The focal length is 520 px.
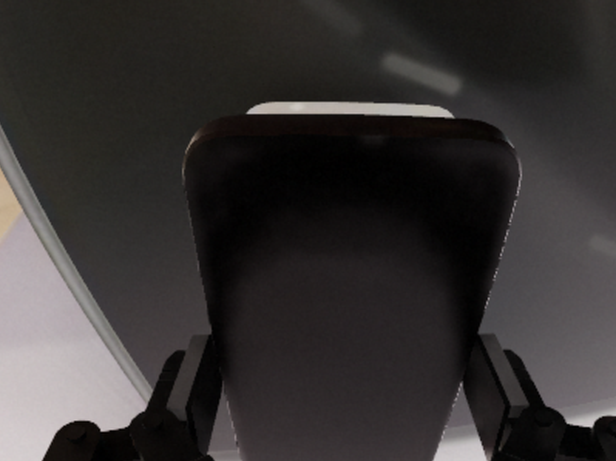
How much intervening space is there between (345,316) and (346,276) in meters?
0.015

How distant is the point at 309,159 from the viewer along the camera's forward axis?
4.35 inches

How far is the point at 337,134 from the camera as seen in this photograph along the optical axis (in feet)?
0.353

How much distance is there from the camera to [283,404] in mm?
164

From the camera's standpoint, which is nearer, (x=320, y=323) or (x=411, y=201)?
(x=411, y=201)

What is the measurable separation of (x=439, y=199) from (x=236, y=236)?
48 mm

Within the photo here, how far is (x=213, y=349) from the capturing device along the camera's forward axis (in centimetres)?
14.9

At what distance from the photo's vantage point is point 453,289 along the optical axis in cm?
13.2

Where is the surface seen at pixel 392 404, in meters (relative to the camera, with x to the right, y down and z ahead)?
(0.028, 0.058, 0.163)

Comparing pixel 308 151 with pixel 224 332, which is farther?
pixel 224 332

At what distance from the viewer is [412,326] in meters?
0.140

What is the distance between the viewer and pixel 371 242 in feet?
0.405

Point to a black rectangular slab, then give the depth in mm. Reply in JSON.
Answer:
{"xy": [301, 262], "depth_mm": 128}

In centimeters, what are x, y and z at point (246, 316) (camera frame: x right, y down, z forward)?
(-1.7, 2.3, 13.9)

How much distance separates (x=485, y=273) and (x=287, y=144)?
0.201ft

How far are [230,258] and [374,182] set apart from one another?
0.132 feet

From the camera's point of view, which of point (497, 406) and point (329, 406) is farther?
point (329, 406)

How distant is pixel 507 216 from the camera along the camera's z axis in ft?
0.387
